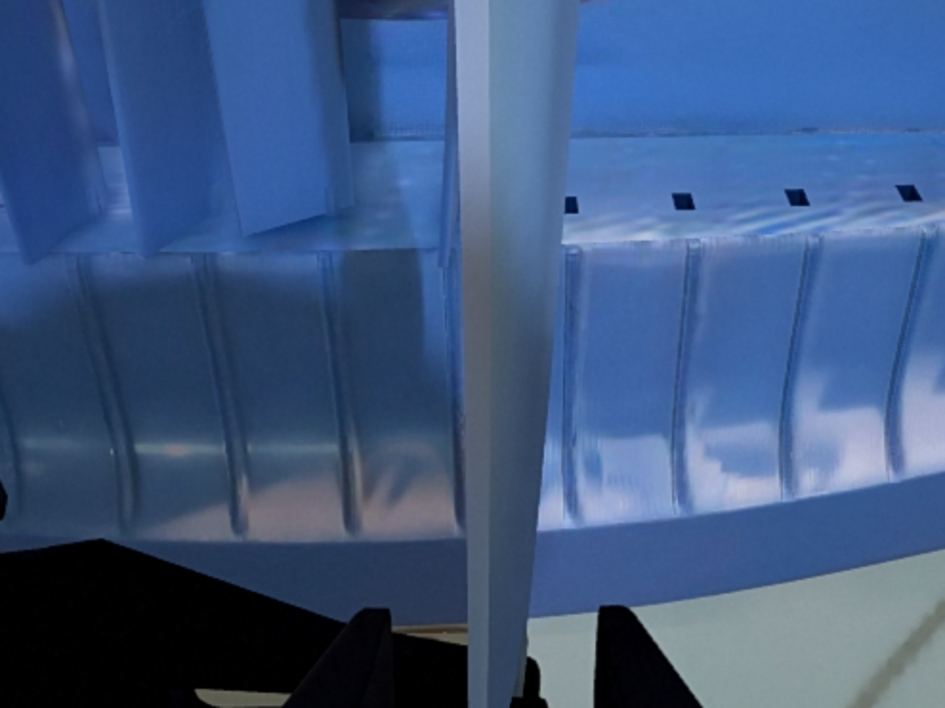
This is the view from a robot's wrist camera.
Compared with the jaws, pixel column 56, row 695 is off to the left.
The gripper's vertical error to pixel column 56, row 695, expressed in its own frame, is 4.4 cm down.
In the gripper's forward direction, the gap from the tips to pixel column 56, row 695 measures 3.8 cm.
